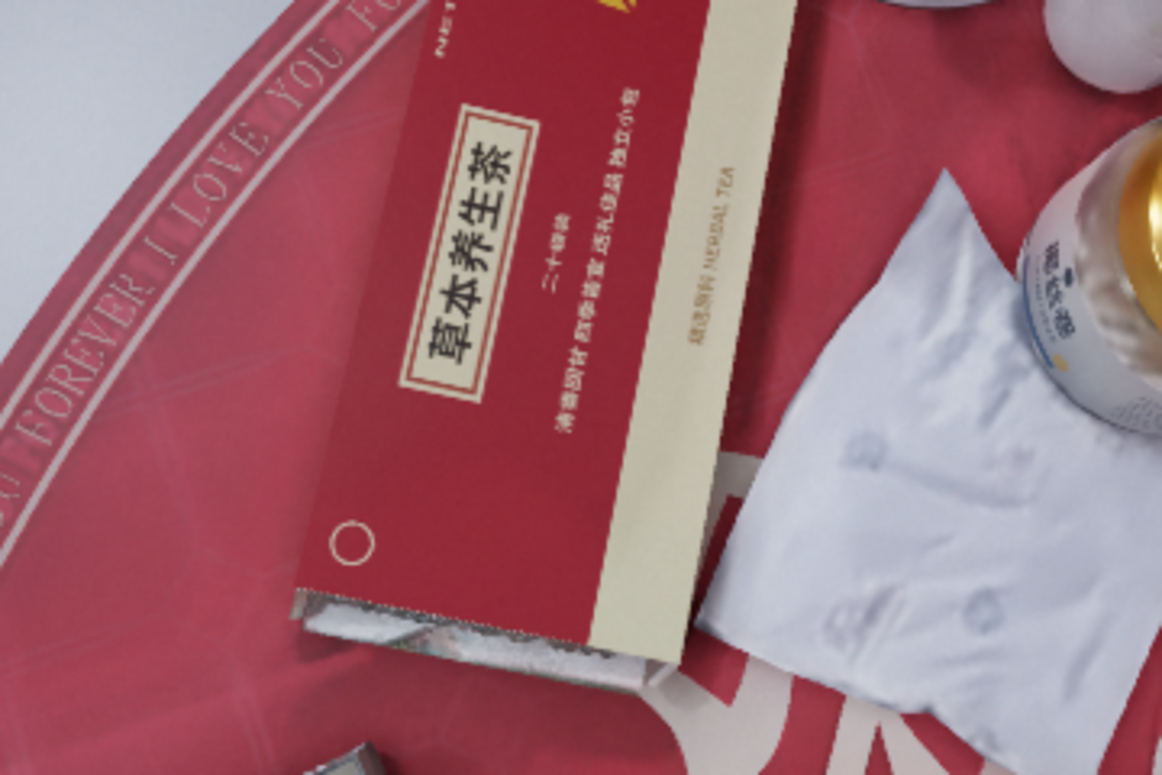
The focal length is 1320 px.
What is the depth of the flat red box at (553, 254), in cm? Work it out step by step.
Actual size ~ 12.6 cm
Opposite edges: (380, 220), (744, 293)
Size in the image = sqrt((744 - 380)**2 + (293 - 220)**2) = 371 px
Depth = focal length * actual size / size in the image = 1320 * 12.6 / 371 = 44.8 cm
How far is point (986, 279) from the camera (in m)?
0.483
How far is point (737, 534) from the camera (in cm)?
46.0
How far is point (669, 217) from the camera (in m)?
0.458
